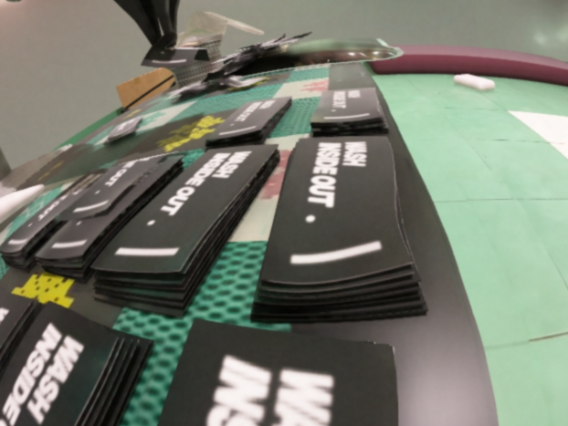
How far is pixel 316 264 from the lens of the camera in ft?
0.23

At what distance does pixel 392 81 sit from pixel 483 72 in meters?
0.62

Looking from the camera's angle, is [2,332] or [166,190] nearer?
[2,332]

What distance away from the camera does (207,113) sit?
0.910 feet

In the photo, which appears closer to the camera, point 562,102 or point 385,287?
point 385,287

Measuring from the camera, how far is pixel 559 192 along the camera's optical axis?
1.468 feet

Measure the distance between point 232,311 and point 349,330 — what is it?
0.03 m

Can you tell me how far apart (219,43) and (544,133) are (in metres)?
0.98

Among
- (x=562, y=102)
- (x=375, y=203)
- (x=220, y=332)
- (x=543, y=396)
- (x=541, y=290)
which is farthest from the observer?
(x=562, y=102)

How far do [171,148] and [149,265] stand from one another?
148 mm

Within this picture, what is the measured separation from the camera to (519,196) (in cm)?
46.5

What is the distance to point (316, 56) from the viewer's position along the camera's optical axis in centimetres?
42.5

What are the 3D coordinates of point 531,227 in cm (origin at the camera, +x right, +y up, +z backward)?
(42.8, -1.8, -39.3)

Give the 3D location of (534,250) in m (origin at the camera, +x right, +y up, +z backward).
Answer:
(0.398, -0.053, -0.354)

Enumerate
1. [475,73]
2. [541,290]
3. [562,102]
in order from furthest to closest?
[475,73], [562,102], [541,290]

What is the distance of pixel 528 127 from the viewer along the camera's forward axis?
72.6 centimetres

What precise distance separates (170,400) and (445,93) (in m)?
1.39

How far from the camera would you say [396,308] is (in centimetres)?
6.4

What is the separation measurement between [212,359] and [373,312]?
0.126 feet

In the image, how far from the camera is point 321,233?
0.261ft

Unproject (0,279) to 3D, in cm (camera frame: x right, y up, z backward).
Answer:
(-16.2, -3.5, -11.3)

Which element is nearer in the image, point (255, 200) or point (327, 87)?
point (255, 200)

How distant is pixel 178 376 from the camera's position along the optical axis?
0.05 m
